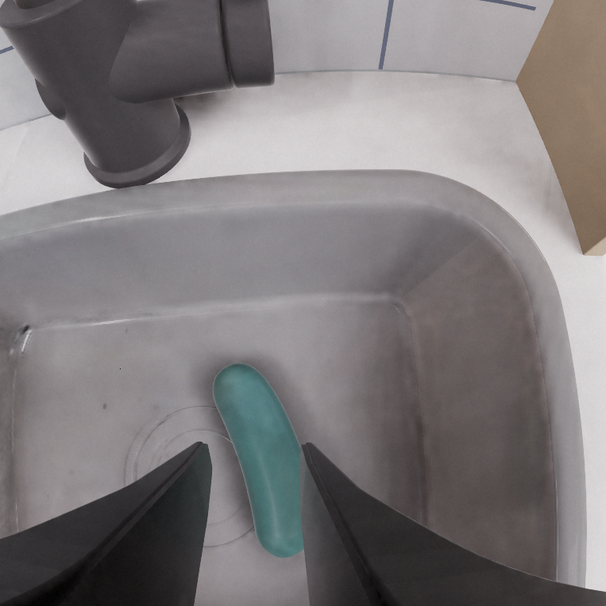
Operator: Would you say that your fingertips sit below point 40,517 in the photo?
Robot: no
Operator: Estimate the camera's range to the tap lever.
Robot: 7.9 cm
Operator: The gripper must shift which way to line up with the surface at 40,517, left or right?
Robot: left
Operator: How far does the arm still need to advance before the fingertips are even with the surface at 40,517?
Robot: 1.3 cm
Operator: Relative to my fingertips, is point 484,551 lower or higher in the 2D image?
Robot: lower
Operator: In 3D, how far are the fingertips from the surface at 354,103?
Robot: 11.4 cm
